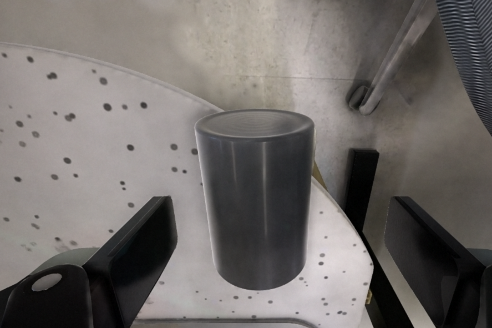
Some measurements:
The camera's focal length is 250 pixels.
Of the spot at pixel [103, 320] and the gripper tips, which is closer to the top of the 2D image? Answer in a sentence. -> The gripper tips are nearer the top of the 2D image than the spot at pixel [103, 320].
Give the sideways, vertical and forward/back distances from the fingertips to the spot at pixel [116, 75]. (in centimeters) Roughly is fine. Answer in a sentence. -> I'd say 7 cm to the left, 5 cm up and 2 cm forward.
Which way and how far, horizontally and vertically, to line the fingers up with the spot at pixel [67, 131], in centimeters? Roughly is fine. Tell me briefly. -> Just 10 cm to the left and 3 cm up.
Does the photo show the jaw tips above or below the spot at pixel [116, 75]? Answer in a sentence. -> The jaw tips appear below the spot at pixel [116, 75] in the photo.
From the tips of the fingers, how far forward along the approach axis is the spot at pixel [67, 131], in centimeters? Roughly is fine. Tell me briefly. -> Around 2 cm to go.
